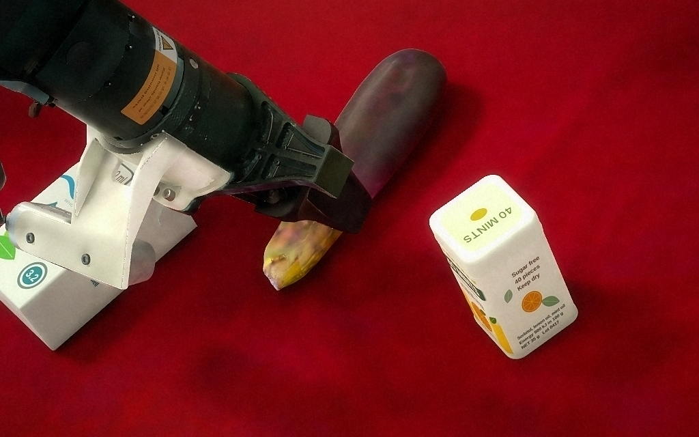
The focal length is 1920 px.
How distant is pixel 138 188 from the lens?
2.966ft

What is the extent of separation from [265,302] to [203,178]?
0.391 ft

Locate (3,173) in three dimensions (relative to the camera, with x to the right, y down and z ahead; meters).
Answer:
(-0.164, -0.021, 0.911)

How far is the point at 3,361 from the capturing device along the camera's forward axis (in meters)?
1.07

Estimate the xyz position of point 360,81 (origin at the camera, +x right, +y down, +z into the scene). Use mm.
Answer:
(6, -80, 1115)

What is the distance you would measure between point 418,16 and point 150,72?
0.29m

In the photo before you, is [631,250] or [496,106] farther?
[496,106]

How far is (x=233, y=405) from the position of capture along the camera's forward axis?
0.99 metres

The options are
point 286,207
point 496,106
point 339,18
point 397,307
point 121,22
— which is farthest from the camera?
point 339,18

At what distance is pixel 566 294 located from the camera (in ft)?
3.08

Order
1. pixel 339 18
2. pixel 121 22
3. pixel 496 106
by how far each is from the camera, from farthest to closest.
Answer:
pixel 339 18
pixel 496 106
pixel 121 22

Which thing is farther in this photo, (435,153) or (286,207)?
(435,153)

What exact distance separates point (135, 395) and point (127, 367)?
0.02m

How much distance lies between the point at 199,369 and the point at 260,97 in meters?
0.16

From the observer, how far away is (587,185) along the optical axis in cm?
100.5

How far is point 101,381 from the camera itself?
1034mm

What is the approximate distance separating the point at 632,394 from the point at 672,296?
59 millimetres

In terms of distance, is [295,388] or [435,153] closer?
[295,388]

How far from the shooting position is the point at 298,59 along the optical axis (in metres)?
1.15

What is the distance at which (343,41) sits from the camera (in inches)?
44.96

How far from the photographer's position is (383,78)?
1.05 metres

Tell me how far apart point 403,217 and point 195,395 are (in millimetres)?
147

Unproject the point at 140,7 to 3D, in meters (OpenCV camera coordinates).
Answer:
(-0.134, -0.135, 1.229)
